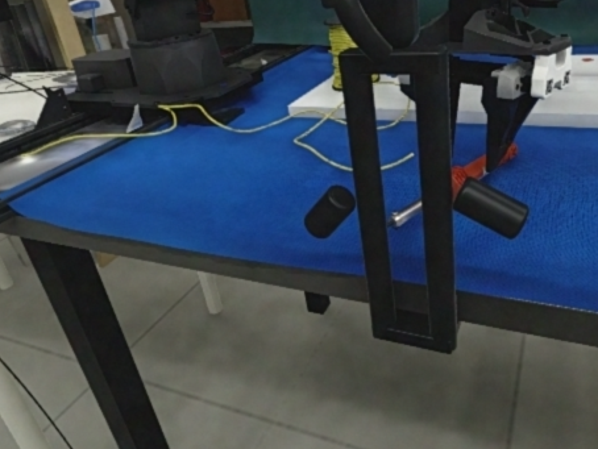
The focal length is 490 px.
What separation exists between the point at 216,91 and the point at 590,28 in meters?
0.65

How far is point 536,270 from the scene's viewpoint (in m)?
0.32

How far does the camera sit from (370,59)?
0.799ft

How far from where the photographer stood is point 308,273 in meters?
0.38

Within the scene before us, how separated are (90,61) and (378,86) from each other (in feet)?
1.49

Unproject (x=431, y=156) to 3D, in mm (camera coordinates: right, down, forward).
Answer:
(72, -37, 259)

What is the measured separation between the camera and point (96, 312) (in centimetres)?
76.4

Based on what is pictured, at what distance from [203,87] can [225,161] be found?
206 mm

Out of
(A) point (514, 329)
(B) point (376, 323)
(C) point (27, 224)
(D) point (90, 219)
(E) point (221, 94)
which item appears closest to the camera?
(A) point (514, 329)

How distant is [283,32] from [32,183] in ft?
2.25

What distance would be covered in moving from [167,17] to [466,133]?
0.46 metres

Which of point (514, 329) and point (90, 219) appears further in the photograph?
point (90, 219)

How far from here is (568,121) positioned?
0.51 metres

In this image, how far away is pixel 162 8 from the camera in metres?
0.70

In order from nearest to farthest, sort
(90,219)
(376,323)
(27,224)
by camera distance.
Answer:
(376,323)
(90,219)
(27,224)

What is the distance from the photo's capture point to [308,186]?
0.49m

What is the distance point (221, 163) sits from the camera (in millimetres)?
572

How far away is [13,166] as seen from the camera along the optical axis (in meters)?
0.67

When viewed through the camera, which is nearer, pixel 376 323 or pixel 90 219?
pixel 376 323

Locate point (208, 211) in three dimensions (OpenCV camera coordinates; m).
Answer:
(-0.082, -0.014, 0.477)

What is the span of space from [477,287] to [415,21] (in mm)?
177

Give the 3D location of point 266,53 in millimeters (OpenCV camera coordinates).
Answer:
(-72, -392, 1107)

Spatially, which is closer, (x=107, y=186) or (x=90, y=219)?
(x=90, y=219)
